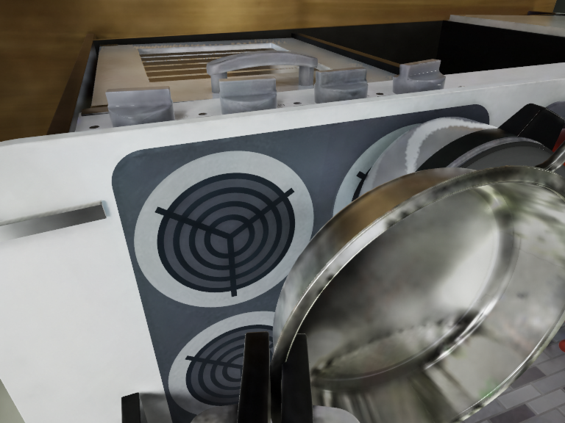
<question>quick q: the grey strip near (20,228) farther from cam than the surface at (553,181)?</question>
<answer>Yes.</answer>
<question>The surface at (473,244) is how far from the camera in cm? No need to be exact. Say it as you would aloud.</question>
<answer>Sixteen centimetres.</answer>
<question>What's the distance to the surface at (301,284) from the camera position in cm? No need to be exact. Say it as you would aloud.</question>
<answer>Eleven centimetres.</answer>
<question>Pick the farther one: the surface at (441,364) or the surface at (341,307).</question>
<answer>The surface at (441,364).</answer>
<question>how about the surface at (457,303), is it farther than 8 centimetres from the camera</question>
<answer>Yes.</answer>
